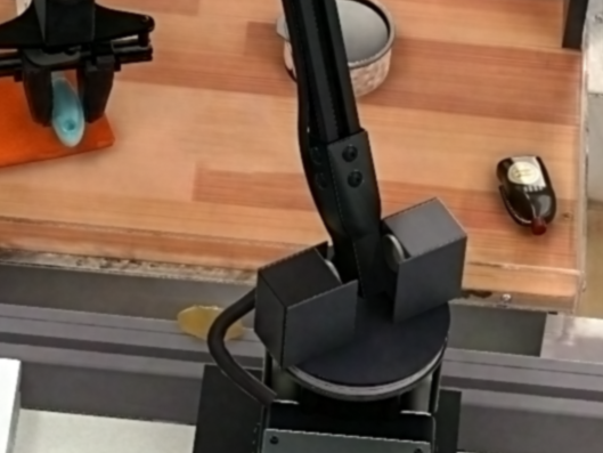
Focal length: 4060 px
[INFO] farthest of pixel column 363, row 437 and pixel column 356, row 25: pixel column 356, row 25
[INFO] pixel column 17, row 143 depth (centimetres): 238
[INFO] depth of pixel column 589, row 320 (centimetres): 243
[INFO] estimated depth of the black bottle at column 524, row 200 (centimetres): 236
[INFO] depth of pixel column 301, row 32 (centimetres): 200
